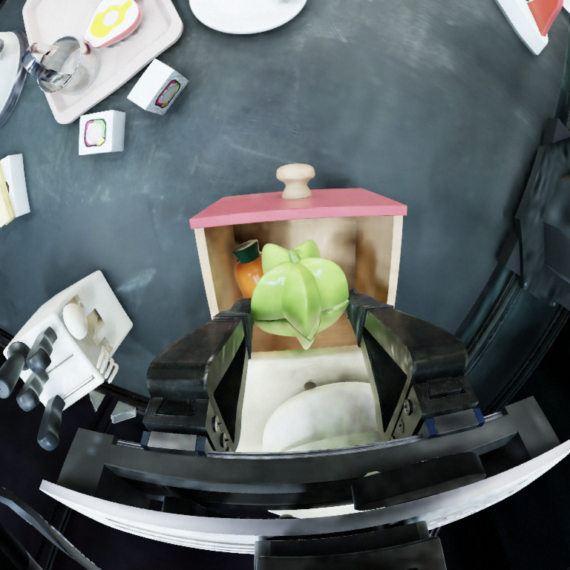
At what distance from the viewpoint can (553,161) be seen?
17.2 centimetres

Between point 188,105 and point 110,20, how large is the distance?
0.385 feet

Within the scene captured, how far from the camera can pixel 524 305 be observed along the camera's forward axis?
282 mm

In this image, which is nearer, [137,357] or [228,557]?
[228,557]

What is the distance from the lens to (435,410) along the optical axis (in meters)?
0.065

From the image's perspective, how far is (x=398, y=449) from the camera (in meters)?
0.059

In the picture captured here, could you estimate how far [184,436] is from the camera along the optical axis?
0.212 feet

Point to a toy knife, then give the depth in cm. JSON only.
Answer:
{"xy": [49, 416], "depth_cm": 13.4}

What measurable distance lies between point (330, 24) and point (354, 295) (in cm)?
22.2

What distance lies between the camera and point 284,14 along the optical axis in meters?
0.148

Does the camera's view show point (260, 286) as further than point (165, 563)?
No

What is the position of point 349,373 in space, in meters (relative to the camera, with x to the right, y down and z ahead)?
(0.041, 0.055, 0.166)

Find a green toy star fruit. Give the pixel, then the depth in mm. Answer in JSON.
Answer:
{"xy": [304, 282], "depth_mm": 115}

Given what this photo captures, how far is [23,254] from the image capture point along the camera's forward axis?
0.785 ft

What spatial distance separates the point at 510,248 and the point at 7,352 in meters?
0.466

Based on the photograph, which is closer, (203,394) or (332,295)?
(203,394)

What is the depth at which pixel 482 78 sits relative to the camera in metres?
0.169

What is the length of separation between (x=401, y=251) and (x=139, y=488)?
262 millimetres

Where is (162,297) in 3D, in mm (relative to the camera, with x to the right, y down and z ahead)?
(-125, 13, 267)
